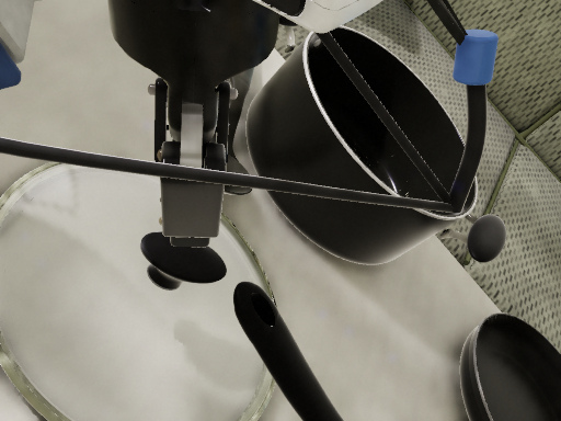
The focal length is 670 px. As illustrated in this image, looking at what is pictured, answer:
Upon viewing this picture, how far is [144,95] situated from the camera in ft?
1.92

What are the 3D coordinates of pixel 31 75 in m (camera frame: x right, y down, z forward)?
(-0.191, -0.104, 0.513)

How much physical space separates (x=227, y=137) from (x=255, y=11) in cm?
7.5

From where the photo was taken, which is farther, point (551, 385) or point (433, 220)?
point (551, 385)

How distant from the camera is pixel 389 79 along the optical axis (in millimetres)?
734

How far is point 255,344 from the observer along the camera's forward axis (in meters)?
0.38

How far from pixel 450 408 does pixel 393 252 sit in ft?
0.50

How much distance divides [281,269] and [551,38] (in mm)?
911

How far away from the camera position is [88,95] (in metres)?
0.54

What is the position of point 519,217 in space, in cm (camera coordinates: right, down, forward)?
(38.5, 1.1, 107.7)

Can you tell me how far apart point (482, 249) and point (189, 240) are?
0.33 meters

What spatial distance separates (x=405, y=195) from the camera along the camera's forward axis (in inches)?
29.49

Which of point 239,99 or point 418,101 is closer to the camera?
point 239,99

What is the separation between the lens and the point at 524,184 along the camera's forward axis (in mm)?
1169

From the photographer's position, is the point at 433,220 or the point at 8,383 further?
the point at 433,220

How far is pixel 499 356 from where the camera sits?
72.0cm

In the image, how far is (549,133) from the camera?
4.217 feet

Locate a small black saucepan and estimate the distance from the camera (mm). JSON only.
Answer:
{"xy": [255, 310], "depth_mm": 396}
